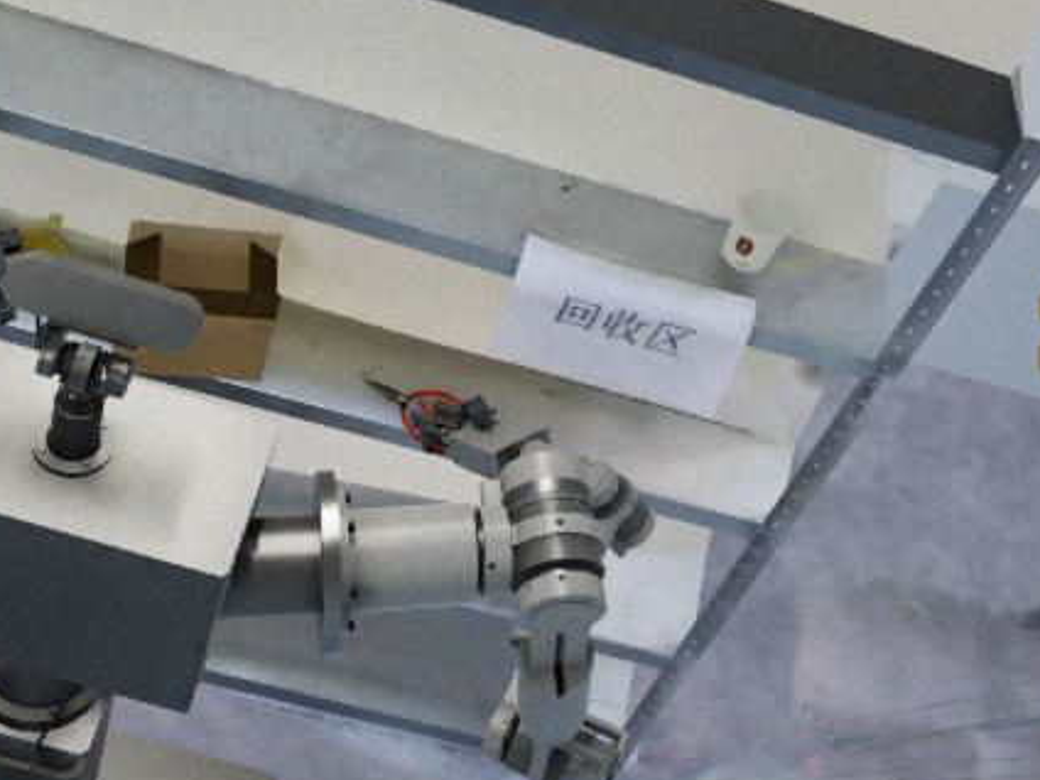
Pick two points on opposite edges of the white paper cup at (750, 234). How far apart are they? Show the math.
Real size: about 10.2 cm
Endpoints: (728, 264), (778, 198)
Size in the image = sqrt((778 - 728)^2 + (264 - 198)^2) = 83 px
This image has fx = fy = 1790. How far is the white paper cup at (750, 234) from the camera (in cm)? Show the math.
Depth = focal length * real size / size in the image = 1790 * 10.2 / 83 = 220.0 cm
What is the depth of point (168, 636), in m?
1.570
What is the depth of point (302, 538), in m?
1.596
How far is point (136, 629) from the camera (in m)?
1.568
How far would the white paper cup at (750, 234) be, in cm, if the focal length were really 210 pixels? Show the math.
Depth = focal length * real size / size in the image = 210 * 10.2 / 83 = 25.8 cm
